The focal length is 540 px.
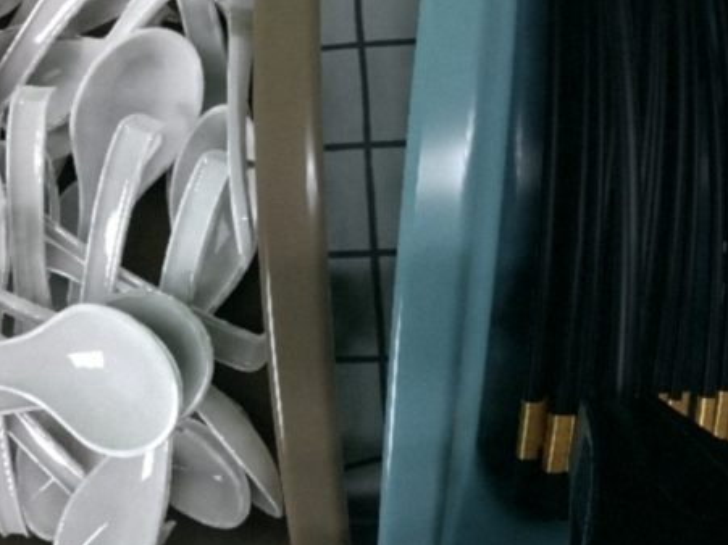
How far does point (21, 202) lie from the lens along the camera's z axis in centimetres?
15.4

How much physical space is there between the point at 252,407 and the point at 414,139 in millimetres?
136

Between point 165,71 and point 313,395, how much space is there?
0.11 meters

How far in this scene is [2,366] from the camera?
0.15m

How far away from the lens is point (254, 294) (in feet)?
0.66

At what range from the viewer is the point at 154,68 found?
0.15 meters

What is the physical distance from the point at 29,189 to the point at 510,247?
165 mm

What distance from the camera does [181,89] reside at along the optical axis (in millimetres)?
154

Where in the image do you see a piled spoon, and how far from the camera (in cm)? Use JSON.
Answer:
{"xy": [29, 152], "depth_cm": 14.7}

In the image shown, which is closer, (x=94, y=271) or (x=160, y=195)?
(x=94, y=271)

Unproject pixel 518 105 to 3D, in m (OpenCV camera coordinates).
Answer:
(0.054, -0.061, 0.183)

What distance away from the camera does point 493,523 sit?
6.52 inches

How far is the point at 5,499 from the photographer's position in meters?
0.17

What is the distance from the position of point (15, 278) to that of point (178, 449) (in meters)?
0.09

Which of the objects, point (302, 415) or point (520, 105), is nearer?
point (302, 415)

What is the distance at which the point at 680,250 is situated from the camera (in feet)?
0.55

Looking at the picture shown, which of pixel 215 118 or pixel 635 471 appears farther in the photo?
pixel 215 118

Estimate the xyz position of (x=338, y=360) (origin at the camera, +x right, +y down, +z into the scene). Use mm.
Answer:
(-10, 33, 203)

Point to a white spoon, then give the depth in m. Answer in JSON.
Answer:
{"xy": [81, 373], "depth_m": 0.145}
